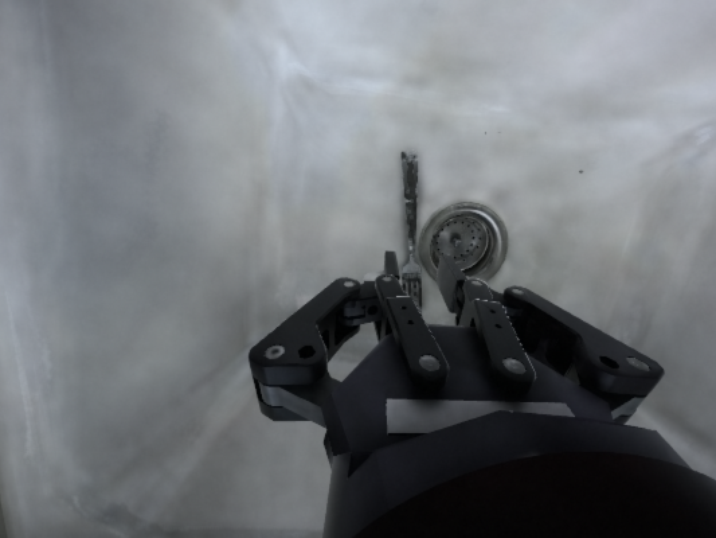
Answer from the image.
is the spot at pixel (317, 32) more distant from the lens than the spot at pixel (519, 318)
A: Yes
B: No
A
is the spot at pixel (324, 475) more distant from the lens than the spot at pixel (280, 59)
A: No
B: Yes
A
is the fork at pixel (409, 174) more distant from the lens than the spot at pixel (398, 424)
A: No
B: Yes
B
is the spot at pixel (273, 499) more distant from the lens than the spot at pixel (297, 39)
A: No
B: Yes
A
How far from the spot at pixel (324, 475) is the spot at pixel (273, 499)?
A: 39 mm
B: 11 mm
C: 21 mm
D: 6 mm
A
How far does the fork at pixel (409, 174) sit from the spot at pixel (297, 39)?
A: 100 mm
B: 164 mm
B
